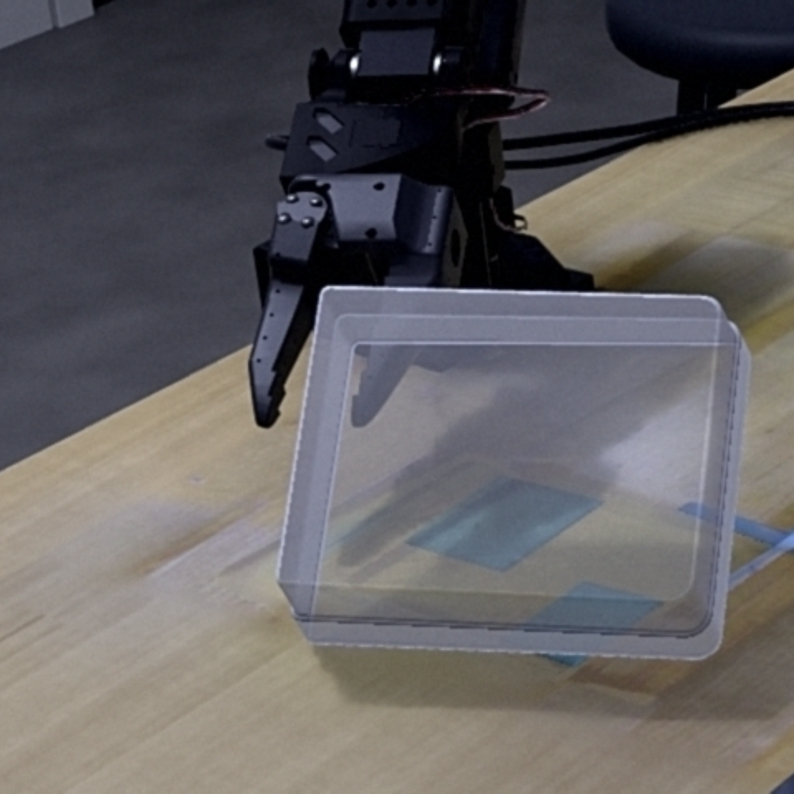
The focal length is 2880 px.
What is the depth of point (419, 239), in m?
1.073
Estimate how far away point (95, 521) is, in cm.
112.8
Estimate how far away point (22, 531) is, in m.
1.128
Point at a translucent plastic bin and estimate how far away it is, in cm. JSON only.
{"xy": [513, 465], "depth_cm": 96.8}
